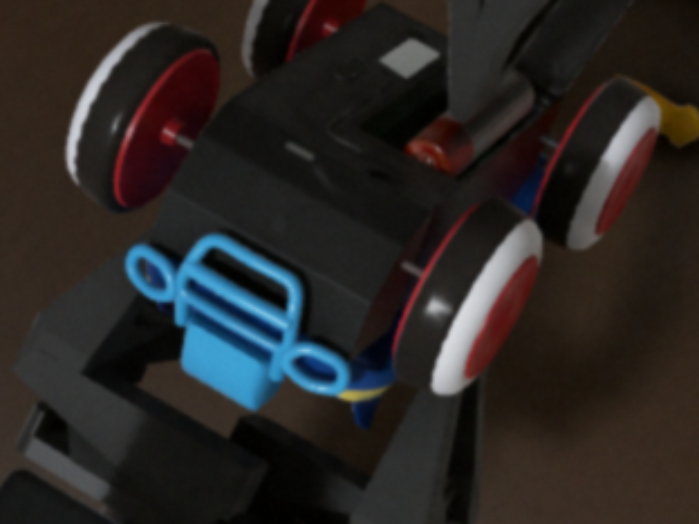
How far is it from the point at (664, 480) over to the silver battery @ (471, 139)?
about 10 inches
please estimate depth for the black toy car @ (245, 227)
about 17 inches
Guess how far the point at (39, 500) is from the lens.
about 16 inches
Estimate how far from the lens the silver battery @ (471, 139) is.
about 18 inches
